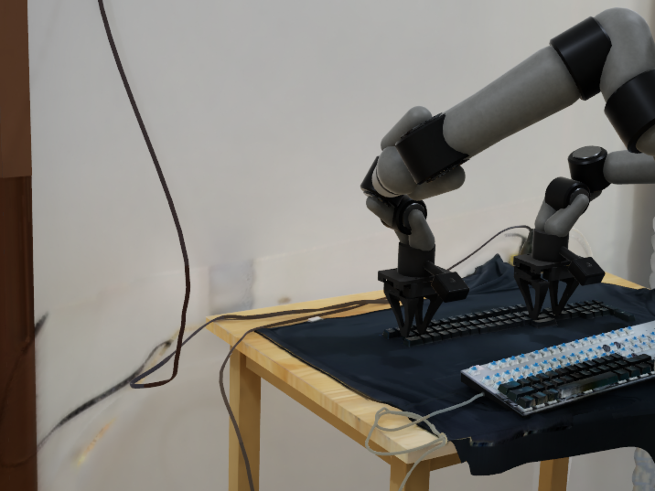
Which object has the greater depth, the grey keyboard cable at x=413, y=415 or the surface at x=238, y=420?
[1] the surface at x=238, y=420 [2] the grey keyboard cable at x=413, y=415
[1] the surface at x=238, y=420
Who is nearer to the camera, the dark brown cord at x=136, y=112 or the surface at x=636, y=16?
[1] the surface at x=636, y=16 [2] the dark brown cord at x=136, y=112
[1] the surface at x=636, y=16
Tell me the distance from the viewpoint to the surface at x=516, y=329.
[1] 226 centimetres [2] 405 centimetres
[1] 226 centimetres
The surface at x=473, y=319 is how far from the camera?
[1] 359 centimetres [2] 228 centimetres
[2] 228 centimetres
